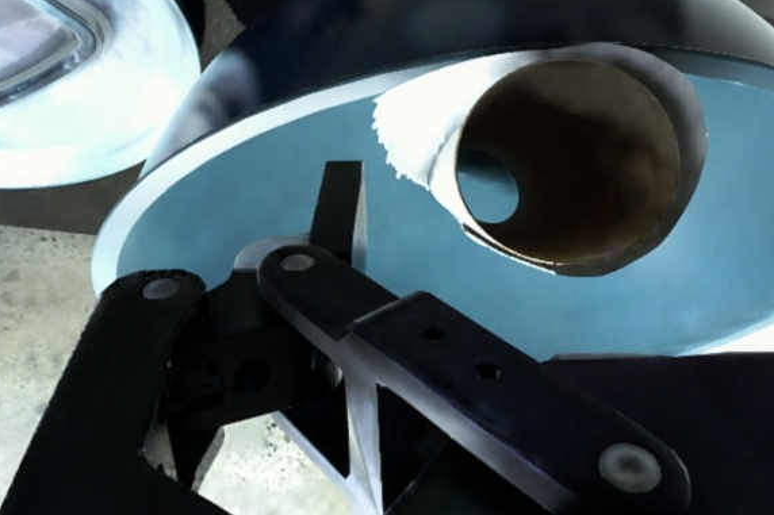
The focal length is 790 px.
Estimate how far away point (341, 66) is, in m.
0.204
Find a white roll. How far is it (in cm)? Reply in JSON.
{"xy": [616, 177], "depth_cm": 20.7}
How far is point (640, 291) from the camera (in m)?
0.419
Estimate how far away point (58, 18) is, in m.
0.314
